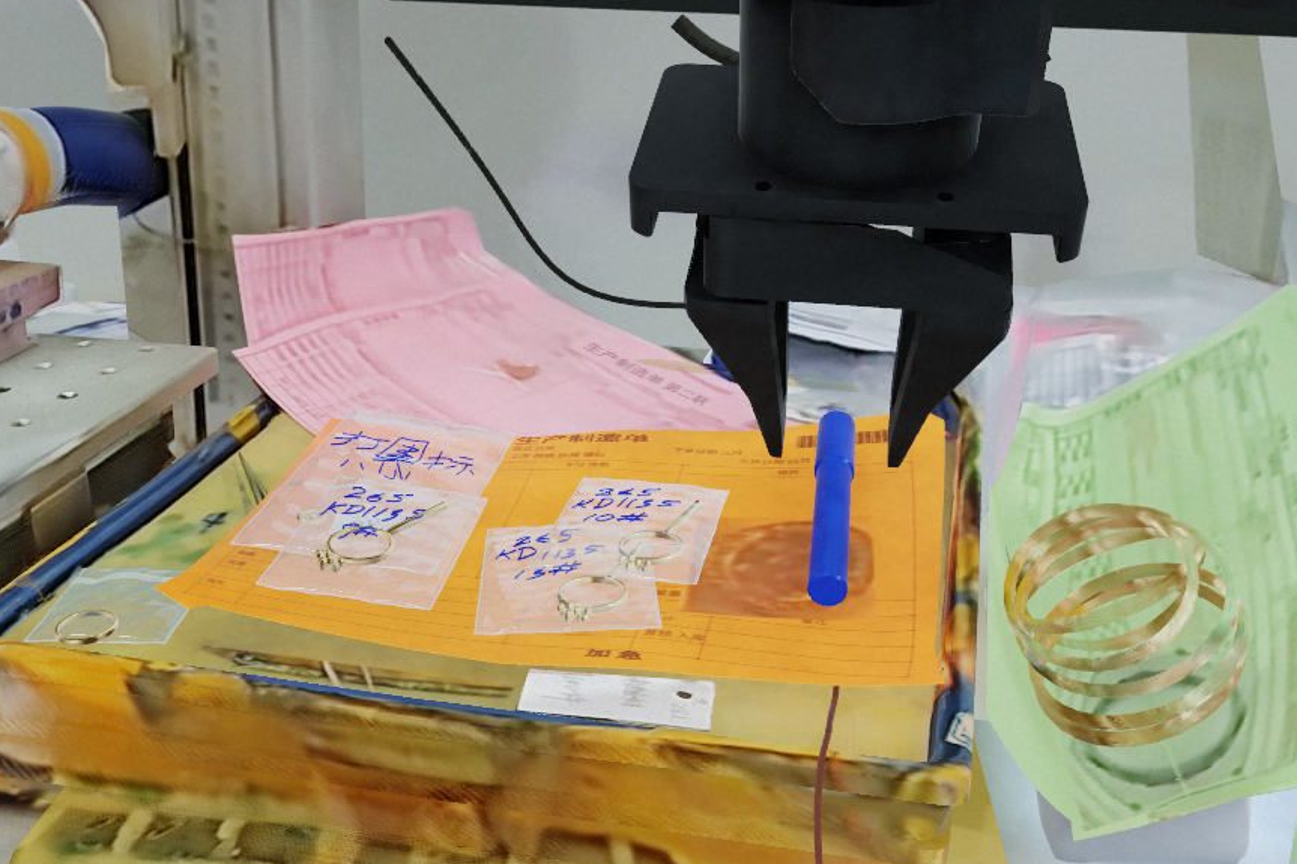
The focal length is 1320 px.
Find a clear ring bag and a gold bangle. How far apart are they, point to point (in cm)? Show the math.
Clear ring bag: at (435, 555), depth ≈ 39.1 cm
Gold bangle: at (1052, 525), depth ≈ 42.5 cm
Offset across the image ≈ 19.3 cm
Depth offset = 42.5 - 39.1 = 3.4 cm
Straight-line distance = sqrt(offset across the image^2 + depth offset^2) = sqrt(19.3^2 + 3.4^2) = 19.6 cm
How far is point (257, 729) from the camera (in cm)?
33.8
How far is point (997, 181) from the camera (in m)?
0.296
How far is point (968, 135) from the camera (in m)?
0.298
